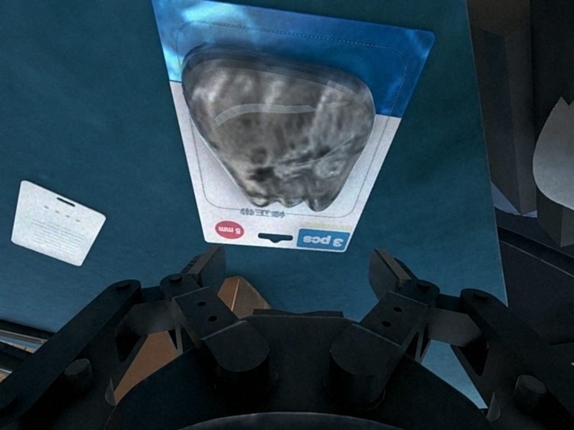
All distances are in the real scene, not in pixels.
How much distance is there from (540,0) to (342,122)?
0.090 metres

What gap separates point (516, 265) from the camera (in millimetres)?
482

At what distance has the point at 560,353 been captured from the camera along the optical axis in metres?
0.374

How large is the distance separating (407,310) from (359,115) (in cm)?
9.0

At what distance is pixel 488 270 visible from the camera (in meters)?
0.248

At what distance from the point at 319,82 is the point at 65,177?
0.187 m

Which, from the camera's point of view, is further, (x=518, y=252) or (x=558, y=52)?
(x=518, y=252)

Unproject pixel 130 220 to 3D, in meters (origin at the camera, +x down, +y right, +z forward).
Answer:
(0.004, -0.130, 0.212)

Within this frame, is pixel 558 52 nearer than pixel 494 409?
No

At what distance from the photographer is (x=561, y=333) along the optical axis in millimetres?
396

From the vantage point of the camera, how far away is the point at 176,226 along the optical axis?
0.706 feet

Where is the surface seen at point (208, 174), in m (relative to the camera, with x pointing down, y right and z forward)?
(-0.027, -0.053, 0.175)

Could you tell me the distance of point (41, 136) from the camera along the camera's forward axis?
0.160 m

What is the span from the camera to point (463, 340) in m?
0.096

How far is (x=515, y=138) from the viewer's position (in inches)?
6.04

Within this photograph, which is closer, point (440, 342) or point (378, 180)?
point (378, 180)

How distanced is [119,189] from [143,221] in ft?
0.112
